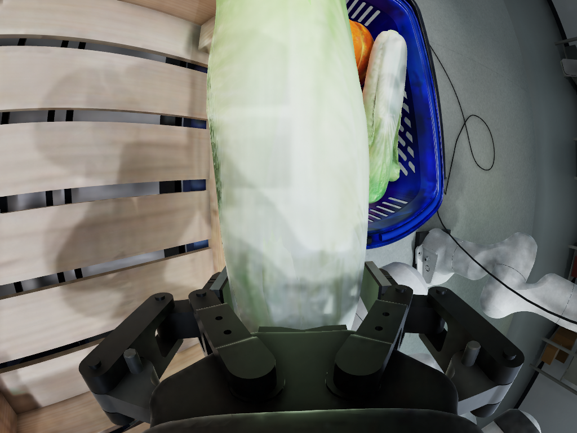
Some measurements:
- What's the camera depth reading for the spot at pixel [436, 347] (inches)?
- Depth: 3 inches.
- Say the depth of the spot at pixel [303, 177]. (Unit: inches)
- Approximately 4 inches.
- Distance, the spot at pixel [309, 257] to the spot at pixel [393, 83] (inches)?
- About 15 inches, straight-line.
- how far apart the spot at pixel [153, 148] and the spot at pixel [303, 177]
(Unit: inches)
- My estimate is 8 inches.
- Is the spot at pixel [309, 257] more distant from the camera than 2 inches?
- yes
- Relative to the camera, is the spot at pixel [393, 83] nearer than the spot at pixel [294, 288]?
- no
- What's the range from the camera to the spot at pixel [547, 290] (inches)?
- 14 inches.
